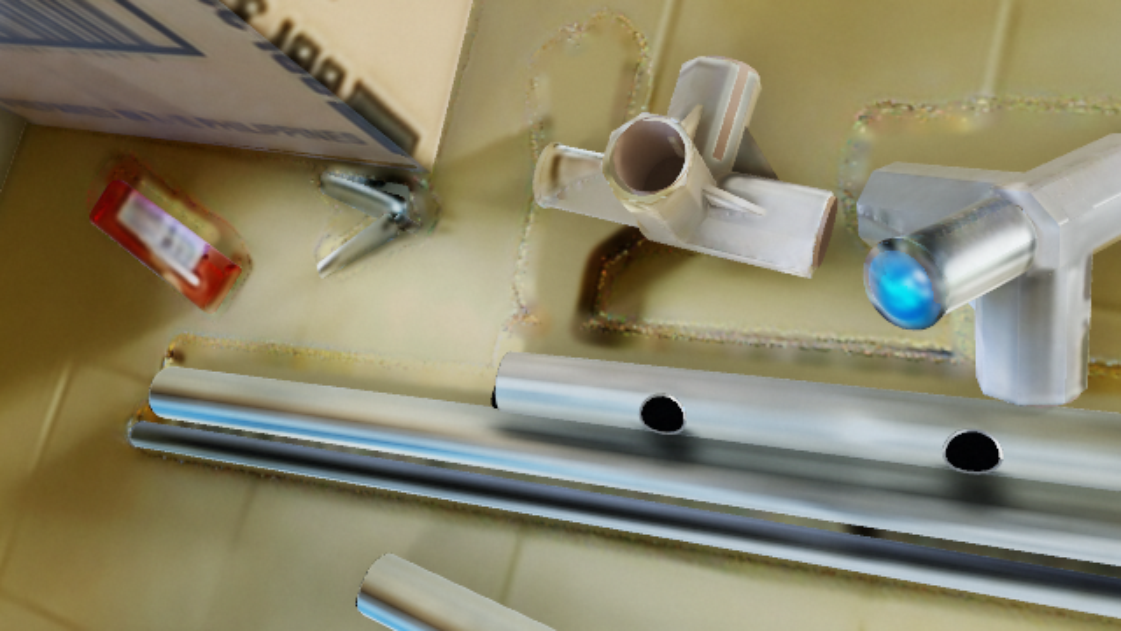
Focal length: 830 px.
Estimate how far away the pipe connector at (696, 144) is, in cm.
26.0
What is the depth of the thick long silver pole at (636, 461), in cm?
25.4
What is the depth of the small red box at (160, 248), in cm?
34.1
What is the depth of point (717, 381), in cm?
24.8
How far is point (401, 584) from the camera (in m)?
0.27
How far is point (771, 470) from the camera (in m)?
0.24
